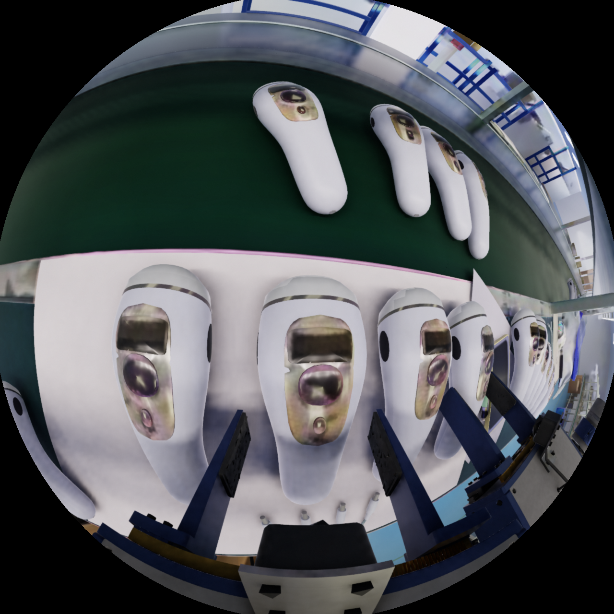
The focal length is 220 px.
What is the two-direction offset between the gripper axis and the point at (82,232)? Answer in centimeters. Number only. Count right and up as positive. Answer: (-23.0, 15.1)
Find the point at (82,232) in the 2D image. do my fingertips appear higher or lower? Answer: lower
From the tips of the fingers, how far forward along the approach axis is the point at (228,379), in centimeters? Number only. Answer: 3.0
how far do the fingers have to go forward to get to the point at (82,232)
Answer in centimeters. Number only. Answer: 3.1
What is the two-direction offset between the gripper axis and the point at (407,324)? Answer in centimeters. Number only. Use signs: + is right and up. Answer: (6.9, 6.1)
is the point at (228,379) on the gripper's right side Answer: no
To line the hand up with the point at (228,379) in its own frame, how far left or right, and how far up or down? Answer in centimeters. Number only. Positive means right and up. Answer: (-6.2, 1.8)
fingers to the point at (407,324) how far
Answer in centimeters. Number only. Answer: 9.7
